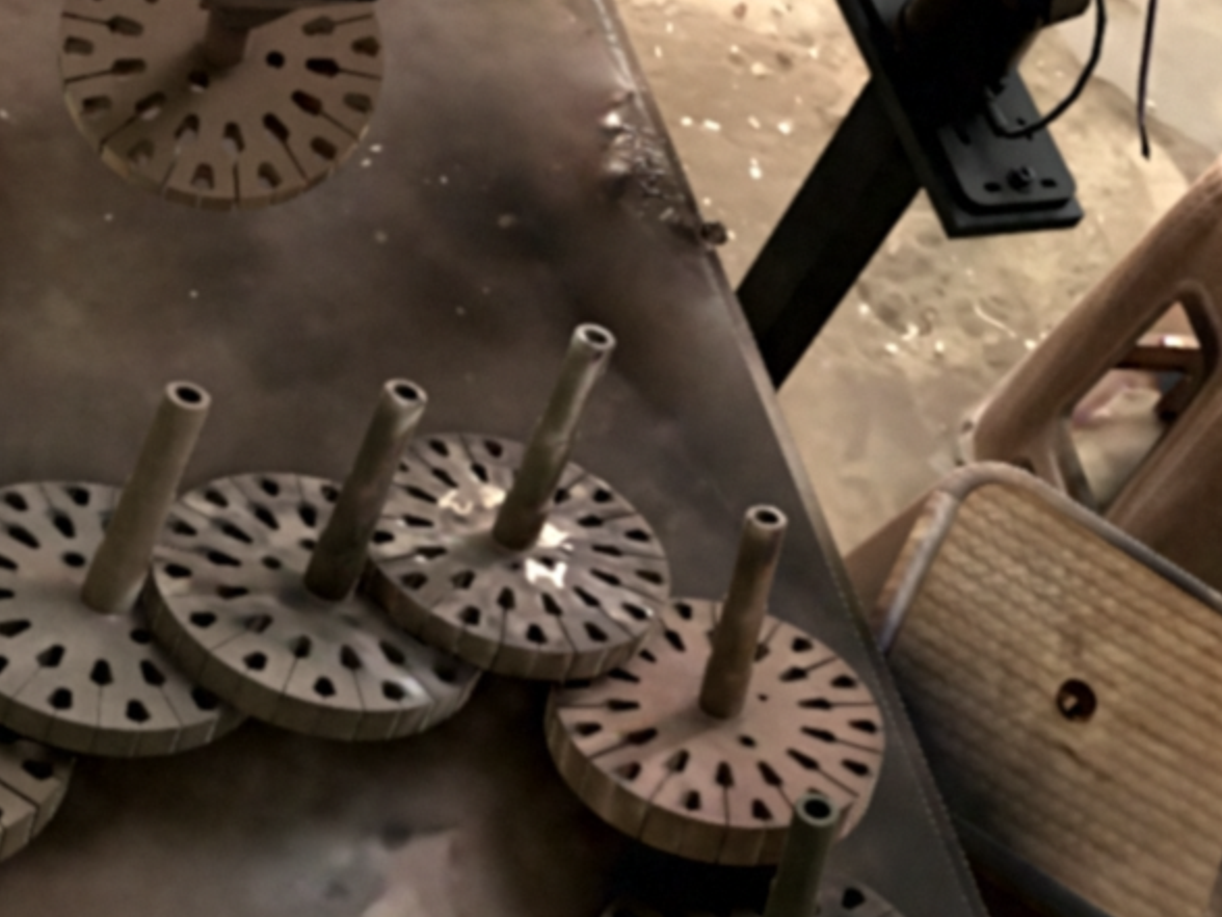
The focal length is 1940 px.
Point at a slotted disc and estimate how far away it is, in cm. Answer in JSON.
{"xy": [192, 42], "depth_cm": 76.4}
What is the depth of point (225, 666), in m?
0.648
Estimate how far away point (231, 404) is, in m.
0.777
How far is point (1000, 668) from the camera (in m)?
1.140
